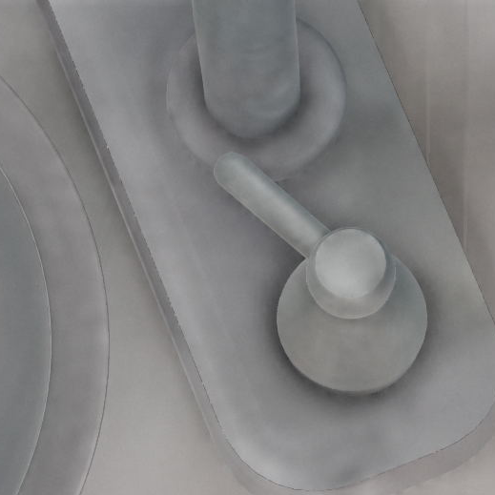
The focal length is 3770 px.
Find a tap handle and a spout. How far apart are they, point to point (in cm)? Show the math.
Tap handle: pixel (359, 303), depth: about 66.9 cm
Spout: pixel (267, 59), depth: about 67.7 cm
Offset across the image: about 4.7 cm
Depth offset = 67.7 - 66.9 = 0.8 cm
Straight-line distance = sqrt(offset across the image^2 + depth offset^2) = sqrt(4.7^2 + 0.8^2) = 4.8 cm
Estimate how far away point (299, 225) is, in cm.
67.5
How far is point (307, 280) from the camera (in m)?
0.674
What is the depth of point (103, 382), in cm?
72.6
